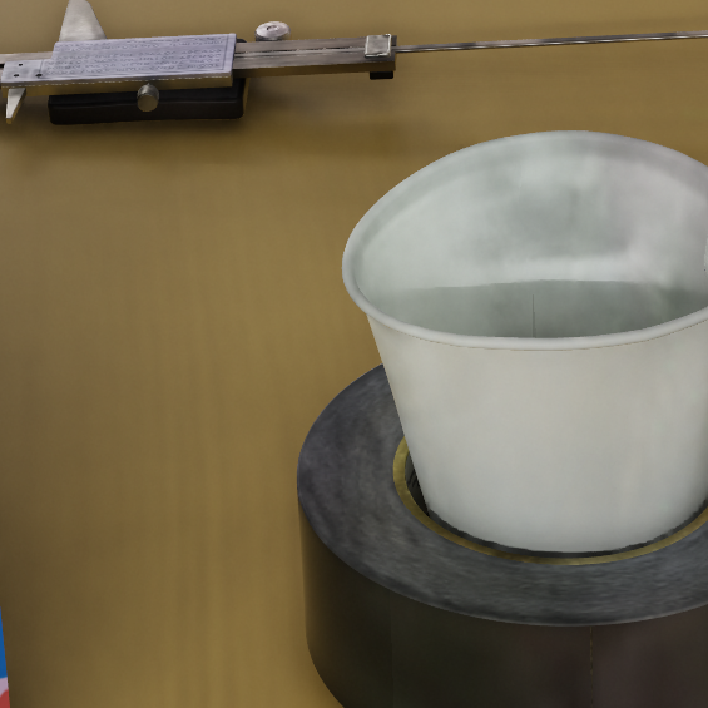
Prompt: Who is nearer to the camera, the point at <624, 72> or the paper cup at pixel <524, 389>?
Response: the paper cup at pixel <524, 389>

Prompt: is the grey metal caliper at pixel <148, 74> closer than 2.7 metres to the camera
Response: yes

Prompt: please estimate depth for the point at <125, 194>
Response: 1.122 metres

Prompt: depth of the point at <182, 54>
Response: 1.160 metres

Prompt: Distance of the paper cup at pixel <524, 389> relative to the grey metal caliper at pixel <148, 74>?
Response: 0.317 metres

